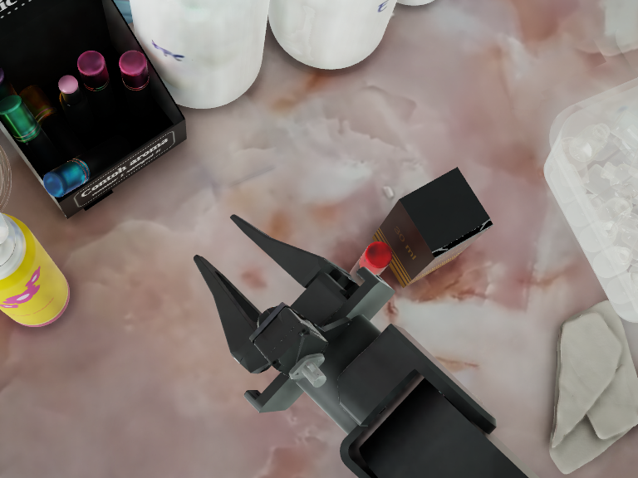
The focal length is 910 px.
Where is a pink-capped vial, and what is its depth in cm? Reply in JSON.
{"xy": [139, 91], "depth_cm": 65.6}
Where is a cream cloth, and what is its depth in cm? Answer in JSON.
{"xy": [602, 409], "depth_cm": 68.3}
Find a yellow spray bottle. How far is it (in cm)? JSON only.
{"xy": [22, 279], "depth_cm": 52.8}
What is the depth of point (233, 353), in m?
0.522
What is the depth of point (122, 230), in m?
0.682
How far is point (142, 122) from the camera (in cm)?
70.2
